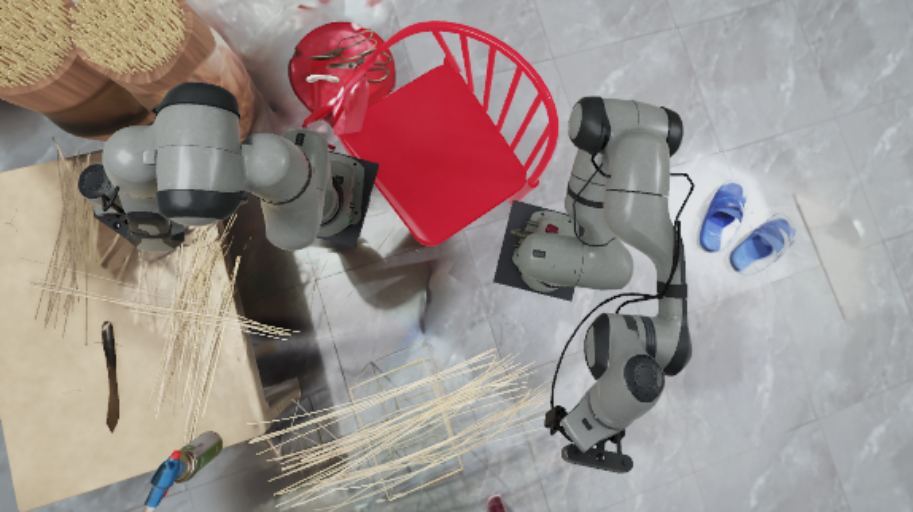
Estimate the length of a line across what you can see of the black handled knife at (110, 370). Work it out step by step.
Real size ≈ 26.3 cm
Edge pixels: (107, 321), (114, 430)
Size in the image = sqrt((114 - 107)^2 + (430 - 321)^2) = 109 px
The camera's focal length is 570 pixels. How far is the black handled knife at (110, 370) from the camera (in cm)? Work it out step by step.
Distance = focal length * real size / size in the image = 570 * 26.3 / 109 = 137.5 cm
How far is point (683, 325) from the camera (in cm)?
98.0
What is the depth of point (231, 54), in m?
1.675
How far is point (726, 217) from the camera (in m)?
2.035
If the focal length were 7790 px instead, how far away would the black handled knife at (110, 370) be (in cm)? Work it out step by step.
Distance = focal length * real size / size in the image = 7790 * 26.3 / 109 = 1879.6 cm
